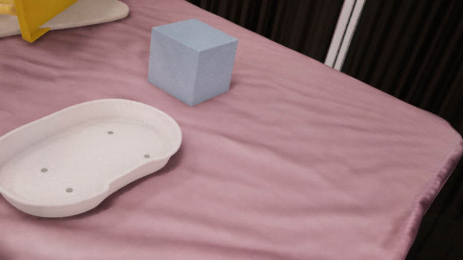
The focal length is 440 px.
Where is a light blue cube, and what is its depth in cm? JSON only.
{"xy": [175, 60], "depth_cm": 48.3}
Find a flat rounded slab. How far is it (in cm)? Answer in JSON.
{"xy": [89, 13], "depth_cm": 65.5}
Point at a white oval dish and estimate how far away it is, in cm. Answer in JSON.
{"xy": [128, 136], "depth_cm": 42.0}
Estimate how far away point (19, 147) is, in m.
0.371
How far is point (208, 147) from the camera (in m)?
0.435
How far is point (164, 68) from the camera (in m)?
0.499
